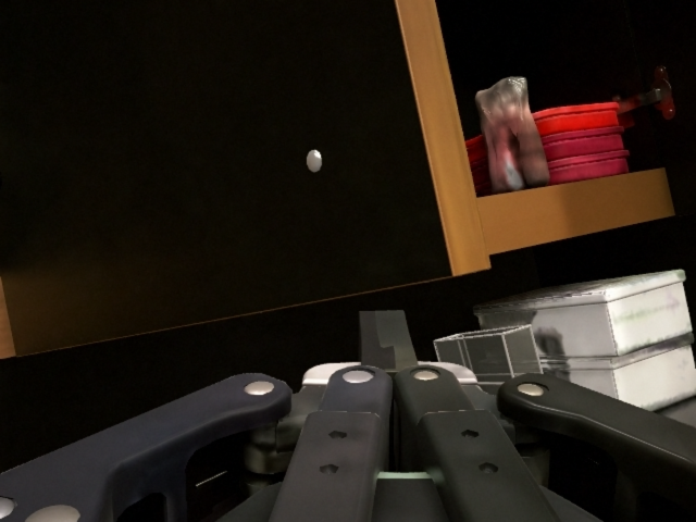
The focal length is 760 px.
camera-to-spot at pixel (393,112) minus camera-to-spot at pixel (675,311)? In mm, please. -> Roughly -561 millimeters.
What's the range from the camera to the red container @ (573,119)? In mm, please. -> Roughly 824 millimeters.
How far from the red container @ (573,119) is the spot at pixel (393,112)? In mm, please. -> Roughly 640 millimeters.
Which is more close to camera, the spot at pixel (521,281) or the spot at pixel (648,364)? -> The spot at pixel (648,364).
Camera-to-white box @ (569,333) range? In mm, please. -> Roughly 799 millimeters.
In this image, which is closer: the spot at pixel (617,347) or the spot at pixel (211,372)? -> The spot at pixel (617,347).
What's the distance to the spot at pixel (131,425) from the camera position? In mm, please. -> Roughly 121 millimeters.
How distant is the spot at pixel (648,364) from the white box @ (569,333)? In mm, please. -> Roughly 86 millimeters.
